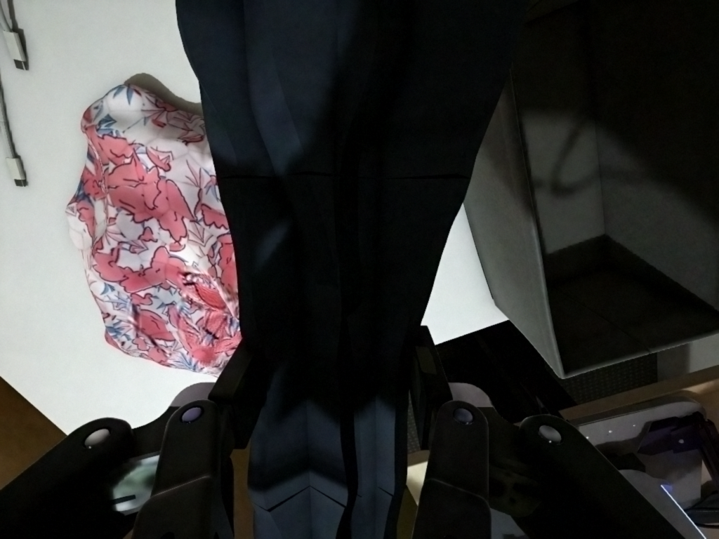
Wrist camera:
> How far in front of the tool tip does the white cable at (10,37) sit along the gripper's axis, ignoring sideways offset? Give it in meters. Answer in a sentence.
The white cable at (10,37) lies ahead of the gripper tips, along the gripper axis, by 0.203 m.
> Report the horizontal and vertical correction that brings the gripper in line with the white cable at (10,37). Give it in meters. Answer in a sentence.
To aim the arm at the white cable at (10,37), jog it 0.286 m left and 0.159 m up.
